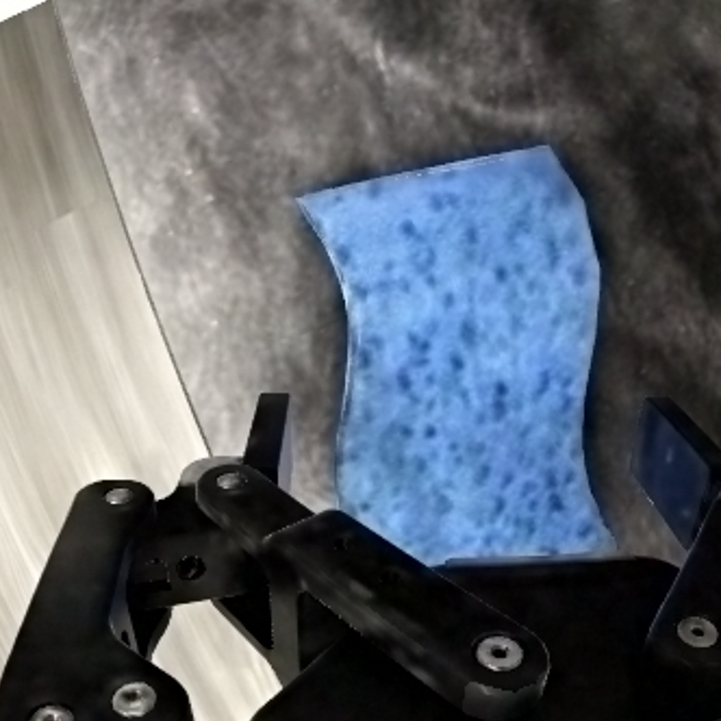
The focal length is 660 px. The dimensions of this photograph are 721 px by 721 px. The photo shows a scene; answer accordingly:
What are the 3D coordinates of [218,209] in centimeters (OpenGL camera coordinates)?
(-4.2, 4.4, -18.7)

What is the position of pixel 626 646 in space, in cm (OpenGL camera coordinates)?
(3.5, -3.7, -7.6)

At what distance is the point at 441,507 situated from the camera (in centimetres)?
17.1

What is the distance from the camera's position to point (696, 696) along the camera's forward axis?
0.07 meters

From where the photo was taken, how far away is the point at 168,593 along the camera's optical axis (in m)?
0.11

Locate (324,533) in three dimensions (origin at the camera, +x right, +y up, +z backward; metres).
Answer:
(-0.005, -0.024, -0.089)

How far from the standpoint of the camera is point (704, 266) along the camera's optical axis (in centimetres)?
18.9

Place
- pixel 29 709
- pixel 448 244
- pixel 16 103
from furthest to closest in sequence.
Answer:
pixel 16 103 > pixel 448 244 > pixel 29 709

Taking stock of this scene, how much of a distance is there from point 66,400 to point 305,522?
1090 mm

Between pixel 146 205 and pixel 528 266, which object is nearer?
pixel 528 266

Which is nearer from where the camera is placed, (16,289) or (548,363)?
(548,363)

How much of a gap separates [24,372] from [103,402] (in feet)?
0.53

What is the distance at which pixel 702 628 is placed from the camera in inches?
2.71

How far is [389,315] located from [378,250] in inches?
0.65

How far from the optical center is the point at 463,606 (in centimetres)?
7.5

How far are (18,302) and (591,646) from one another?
1.16 metres

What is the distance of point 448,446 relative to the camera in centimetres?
16.9

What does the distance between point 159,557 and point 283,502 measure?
0.02m

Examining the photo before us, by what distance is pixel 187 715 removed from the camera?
64mm

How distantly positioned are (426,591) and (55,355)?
111.2cm

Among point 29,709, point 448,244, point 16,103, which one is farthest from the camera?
point 16,103

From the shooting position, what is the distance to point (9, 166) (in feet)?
3.35

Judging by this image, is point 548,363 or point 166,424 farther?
point 166,424
